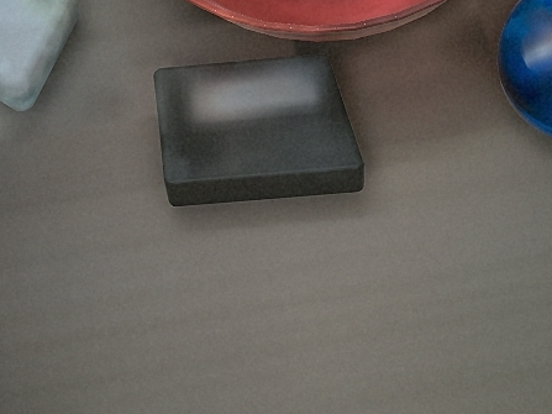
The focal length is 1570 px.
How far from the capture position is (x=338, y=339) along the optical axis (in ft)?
1.78

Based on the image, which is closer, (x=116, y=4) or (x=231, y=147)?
(x=231, y=147)

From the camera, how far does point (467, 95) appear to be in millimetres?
586

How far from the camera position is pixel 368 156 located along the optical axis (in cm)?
57.6

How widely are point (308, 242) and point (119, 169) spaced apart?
7.6 centimetres

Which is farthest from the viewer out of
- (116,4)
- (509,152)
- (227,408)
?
(116,4)

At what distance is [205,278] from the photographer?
1.826 feet

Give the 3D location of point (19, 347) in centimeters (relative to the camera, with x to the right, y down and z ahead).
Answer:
(-9.0, 4.9, 54.7)

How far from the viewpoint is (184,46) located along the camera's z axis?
0.60 metres

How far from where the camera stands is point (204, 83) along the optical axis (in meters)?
0.57

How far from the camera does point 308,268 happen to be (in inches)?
21.91

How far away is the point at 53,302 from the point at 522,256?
166mm

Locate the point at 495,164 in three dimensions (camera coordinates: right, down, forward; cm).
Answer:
(8.0, -1.5, 57.2)

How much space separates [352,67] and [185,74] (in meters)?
0.07

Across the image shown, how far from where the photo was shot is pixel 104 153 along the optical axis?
581 millimetres

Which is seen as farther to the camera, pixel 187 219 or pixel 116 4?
pixel 116 4

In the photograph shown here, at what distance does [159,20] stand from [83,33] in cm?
3.0

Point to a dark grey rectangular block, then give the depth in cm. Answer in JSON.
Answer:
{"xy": [290, 126], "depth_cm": 56.0}
